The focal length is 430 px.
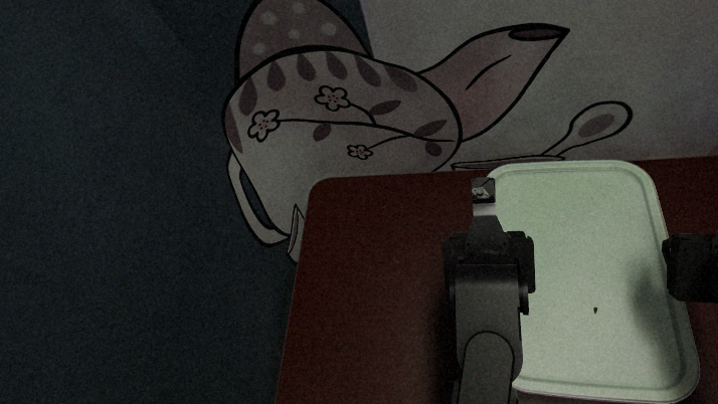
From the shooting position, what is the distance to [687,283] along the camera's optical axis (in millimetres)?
457

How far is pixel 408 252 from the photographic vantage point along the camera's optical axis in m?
0.780

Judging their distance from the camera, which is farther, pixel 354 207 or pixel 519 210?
pixel 354 207

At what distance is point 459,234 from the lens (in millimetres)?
537

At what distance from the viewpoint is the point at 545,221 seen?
0.665 metres

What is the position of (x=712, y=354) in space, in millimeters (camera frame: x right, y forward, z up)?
(486, 599, -209)

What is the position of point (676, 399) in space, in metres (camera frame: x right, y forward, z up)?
(0.376, 0.516, -0.234)

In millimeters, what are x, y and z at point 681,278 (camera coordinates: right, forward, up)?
(339, 458, -81)

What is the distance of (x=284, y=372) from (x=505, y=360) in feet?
1.498

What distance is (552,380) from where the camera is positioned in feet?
1.831

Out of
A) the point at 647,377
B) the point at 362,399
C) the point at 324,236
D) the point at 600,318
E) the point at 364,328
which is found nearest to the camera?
the point at 647,377

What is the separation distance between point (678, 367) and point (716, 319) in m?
0.148

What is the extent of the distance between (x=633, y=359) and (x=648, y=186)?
25.9 cm

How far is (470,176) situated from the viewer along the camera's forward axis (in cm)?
82.9

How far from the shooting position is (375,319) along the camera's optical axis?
0.735 m

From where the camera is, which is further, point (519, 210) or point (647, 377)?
point (519, 210)

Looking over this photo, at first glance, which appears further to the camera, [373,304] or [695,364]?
[373,304]

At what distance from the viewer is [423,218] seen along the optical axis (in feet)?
2.649

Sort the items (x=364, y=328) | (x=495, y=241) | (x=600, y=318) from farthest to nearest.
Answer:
(x=364, y=328) > (x=600, y=318) > (x=495, y=241)

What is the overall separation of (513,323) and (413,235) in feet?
1.335

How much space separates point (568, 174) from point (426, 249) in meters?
0.262

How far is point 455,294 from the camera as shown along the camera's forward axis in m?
0.424

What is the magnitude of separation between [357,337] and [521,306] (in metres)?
0.376
